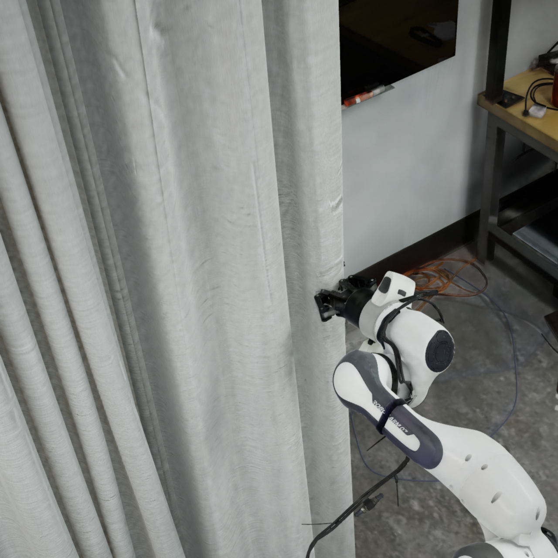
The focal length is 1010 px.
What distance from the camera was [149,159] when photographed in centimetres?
153.6

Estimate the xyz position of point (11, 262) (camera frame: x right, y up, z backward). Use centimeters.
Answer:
(-42.1, 2.6, -159.2)

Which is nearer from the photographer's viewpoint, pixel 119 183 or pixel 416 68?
pixel 119 183

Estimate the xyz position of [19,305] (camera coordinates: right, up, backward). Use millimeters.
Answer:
(-385, -40, -1499)

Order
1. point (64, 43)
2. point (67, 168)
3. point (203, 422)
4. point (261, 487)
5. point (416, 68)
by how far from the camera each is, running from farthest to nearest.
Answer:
1. point (416, 68)
2. point (261, 487)
3. point (203, 422)
4. point (67, 168)
5. point (64, 43)

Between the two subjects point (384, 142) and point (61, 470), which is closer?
point (61, 470)

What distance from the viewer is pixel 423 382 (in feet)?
5.72

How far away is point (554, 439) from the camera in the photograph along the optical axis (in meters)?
3.51

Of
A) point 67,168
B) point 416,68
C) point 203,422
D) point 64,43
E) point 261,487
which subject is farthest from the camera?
point 416,68

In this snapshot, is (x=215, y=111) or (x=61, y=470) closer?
(x=215, y=111)

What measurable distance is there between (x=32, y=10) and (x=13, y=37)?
0.12 meters

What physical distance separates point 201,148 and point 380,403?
51.1cm

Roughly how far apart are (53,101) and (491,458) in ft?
2.79

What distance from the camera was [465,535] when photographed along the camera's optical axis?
3249 millimetres

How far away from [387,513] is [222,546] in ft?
4.01

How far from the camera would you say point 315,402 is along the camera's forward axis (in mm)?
2244

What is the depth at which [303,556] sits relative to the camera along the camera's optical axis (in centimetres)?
236.4

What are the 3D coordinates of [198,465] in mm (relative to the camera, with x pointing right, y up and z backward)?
(-160, -372, -2017)

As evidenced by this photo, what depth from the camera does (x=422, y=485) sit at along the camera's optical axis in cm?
339.9

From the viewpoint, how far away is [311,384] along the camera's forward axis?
2224mm

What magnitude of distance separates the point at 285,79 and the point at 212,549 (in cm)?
106.5

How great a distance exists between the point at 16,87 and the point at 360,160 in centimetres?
237.6

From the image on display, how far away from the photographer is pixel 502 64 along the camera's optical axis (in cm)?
357.3
